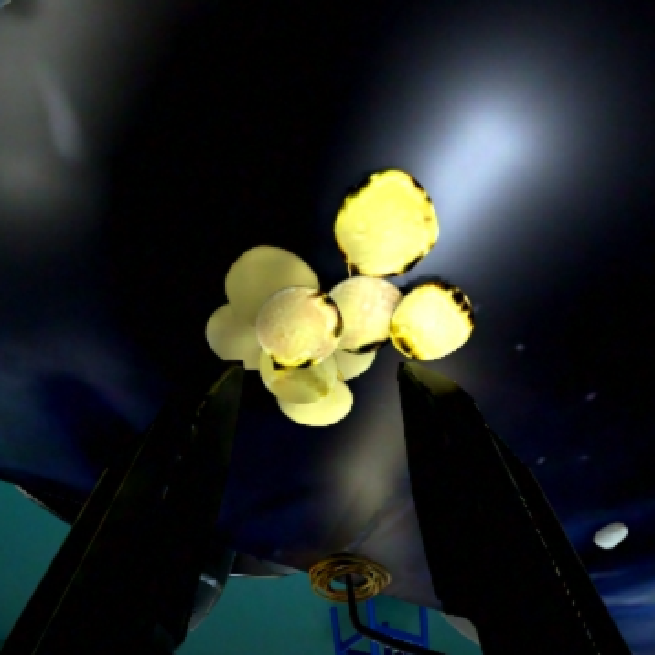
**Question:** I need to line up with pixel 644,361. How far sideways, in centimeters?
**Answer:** 13.8 to the right

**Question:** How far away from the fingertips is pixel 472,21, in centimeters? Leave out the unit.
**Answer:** 10.2

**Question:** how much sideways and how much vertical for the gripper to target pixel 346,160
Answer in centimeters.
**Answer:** 0.9 to the right, 4.7 up

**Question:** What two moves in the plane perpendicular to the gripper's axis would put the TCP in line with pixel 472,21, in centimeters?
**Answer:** 4.2 to the right, 8.1 up

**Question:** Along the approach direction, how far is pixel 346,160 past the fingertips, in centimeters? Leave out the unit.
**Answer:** 4.6

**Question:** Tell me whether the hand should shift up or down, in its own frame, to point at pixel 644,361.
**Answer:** down

